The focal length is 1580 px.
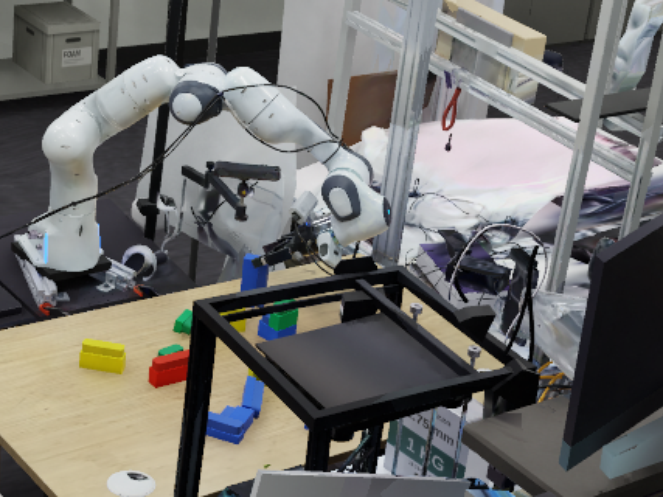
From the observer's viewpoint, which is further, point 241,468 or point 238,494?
point 241,468

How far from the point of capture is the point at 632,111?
3626 millimetres

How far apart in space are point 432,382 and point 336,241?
3.746ft

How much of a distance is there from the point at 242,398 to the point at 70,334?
0.468 m

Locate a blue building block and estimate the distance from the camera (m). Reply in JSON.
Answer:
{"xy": [224, 430], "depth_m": 3.248}

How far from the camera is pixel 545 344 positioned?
3.126 metres

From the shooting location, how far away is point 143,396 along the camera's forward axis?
337.7 cm

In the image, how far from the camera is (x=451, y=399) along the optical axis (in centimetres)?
258.6

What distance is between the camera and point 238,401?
11.169 ft

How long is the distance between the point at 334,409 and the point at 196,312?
367 millimetres

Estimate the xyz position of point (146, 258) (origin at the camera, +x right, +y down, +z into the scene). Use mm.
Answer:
(-467, 25, 4005)

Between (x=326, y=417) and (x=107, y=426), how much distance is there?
1.036 metres

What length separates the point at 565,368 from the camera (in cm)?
308.0

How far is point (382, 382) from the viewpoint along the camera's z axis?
8.322 feet

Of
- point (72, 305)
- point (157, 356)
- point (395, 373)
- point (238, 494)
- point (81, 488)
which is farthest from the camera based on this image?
point (72, 305)

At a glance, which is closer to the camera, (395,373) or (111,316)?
(395,373)

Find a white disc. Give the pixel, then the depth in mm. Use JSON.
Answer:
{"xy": [117, 485], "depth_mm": 3063}

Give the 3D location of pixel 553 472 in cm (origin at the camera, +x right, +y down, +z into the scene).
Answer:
(32.9, 33.3, 234.5)

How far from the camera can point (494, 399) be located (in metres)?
2.509
